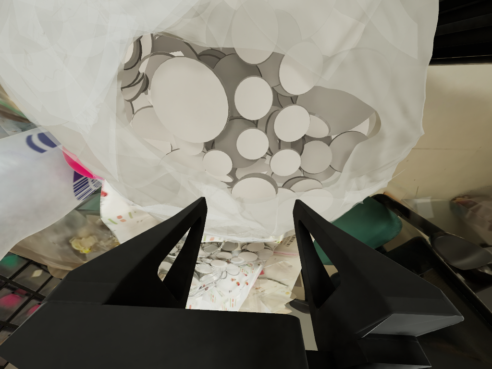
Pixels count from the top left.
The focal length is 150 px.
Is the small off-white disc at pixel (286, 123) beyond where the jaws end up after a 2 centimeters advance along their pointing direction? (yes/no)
Yes.
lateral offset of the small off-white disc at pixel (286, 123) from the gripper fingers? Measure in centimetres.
3 centimeters to the right.
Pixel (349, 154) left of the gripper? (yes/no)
No.
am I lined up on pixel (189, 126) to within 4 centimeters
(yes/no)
No.
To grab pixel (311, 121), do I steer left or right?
Right, that's it.
